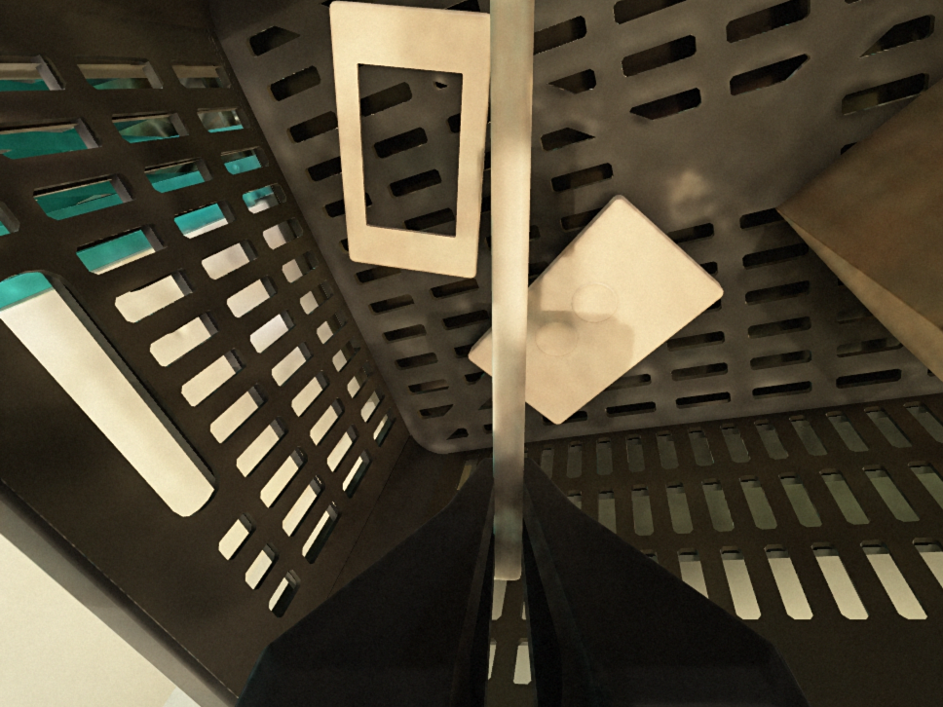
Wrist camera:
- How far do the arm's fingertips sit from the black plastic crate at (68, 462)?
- It's 13.1 cm.
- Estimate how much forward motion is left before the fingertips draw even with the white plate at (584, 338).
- 13.3 cm more.
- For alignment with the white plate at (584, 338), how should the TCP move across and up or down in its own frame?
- Move 4.3 cm right and 1.4 cm down.
